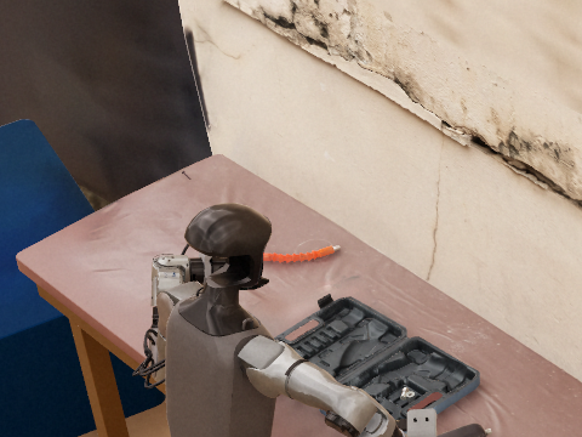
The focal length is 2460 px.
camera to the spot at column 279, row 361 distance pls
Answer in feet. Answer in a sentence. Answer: The camera's distance to the spot at column 279, row 361 comes out to 13.2 ft.
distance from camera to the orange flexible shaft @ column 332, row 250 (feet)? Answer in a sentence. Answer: In this image, the depth of the orange flexible shaft @ column 332, row 250 is roughly 15.9 ft.
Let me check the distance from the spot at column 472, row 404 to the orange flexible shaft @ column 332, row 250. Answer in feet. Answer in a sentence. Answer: The real-world distance between the spot at column 472, row 404 and the orange flexible shaft @ column 332, row 250 is approximately 1.9 ft.
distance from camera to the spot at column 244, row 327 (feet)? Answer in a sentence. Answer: The distance from the camera to the spot at column 244, row 327 is 13.4 ft.
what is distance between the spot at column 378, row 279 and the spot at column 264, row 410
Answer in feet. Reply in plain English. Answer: Straight-line distance, the spot at column 378, row 279 to the spot at column 264, row 410: 2.2 ft.
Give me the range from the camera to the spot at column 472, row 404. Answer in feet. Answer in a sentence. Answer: In camera coordinates, the spot at column 472, row 404 has a depth of 14.4 ft.
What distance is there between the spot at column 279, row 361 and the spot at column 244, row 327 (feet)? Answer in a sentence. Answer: The distance separating the spot at column 279, row 361 and the spot at column 244, row 327 is roughly 0.4 ft.
